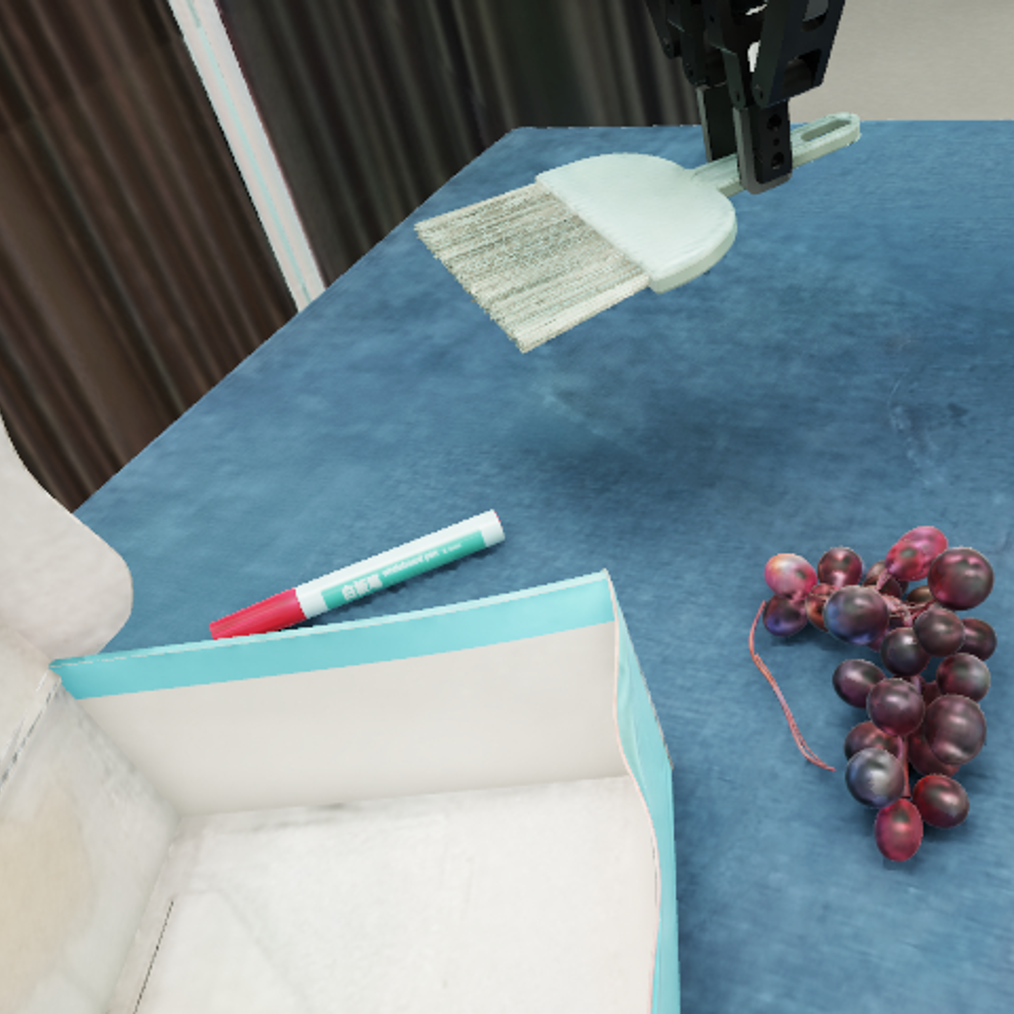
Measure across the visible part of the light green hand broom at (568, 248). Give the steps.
Physical size ≈ 12.4 cm
Edges: (465, 290), (739, 180)
Apparent size = √((739 - 465)² + (290 - 180)²) = 295 px
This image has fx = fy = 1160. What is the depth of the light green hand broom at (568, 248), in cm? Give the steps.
Depth = focal length · physical size / apparent size = 1160 · 12.4 / 295 = 48.8 cm
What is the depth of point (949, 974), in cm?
35.2
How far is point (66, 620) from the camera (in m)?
0.385
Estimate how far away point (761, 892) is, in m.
0.385
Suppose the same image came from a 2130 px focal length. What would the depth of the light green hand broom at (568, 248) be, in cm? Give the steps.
Depth = focal length · physical size / apparent size = 2130 · 12.4 / 295 = 89.5 cm
